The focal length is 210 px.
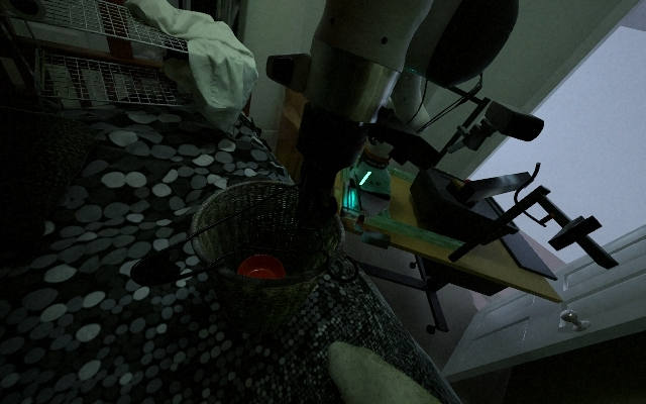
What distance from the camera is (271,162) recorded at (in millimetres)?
1019

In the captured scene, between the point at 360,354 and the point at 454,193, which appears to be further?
the point at 454,193

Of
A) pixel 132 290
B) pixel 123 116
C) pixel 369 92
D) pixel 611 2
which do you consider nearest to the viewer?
pixel 369 92

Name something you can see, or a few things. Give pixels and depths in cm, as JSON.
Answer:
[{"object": "dark flat slab", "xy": [518, 253], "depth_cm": 116.8}, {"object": "white bedsheet", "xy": [222, 71], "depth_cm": 75.6}, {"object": "white wire rack", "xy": [38, 94], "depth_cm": 58.8}, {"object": "black hanger", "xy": [148, 268], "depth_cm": 26.9}]

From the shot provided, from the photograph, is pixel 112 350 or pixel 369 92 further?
pixel 112 350

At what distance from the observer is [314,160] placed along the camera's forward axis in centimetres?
22.5

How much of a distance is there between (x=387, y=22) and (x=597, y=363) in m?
1.87

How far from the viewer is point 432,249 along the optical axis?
0.95 metres

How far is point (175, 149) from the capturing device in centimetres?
83.5

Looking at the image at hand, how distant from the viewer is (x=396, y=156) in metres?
0.23

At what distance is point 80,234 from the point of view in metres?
0.51

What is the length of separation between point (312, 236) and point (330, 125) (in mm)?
366

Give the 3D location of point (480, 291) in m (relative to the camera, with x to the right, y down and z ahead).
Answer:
(0.901, 0.509, 1.213)

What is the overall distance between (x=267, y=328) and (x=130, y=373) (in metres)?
0.24

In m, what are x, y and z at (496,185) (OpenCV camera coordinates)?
(0.323, -0.031, 0.397)

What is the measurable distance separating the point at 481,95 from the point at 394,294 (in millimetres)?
1602

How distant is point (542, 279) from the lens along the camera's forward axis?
1.10 meters

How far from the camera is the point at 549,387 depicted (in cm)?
114.0
